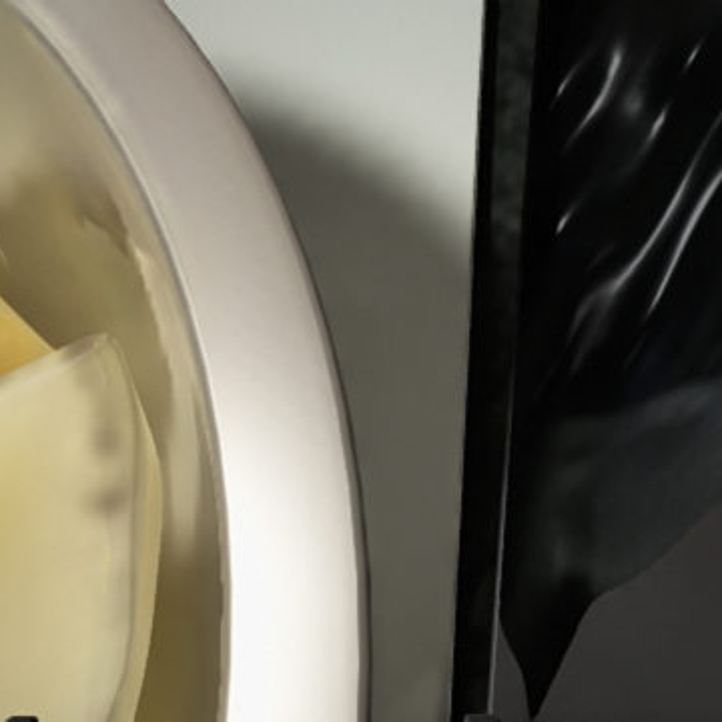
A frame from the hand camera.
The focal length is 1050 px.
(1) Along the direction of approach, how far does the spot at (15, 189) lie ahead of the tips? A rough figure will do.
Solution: ~12 centimeters
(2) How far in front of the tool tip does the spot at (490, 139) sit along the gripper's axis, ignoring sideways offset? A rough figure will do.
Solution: ~18 centimeters
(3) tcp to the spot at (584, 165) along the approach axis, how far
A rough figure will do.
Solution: ~19 centimeters
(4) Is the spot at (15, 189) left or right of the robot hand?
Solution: left
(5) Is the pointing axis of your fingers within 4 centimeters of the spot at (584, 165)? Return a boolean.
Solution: false
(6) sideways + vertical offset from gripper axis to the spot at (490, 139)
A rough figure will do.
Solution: right: 6 centimeters, up: 3 centimeters
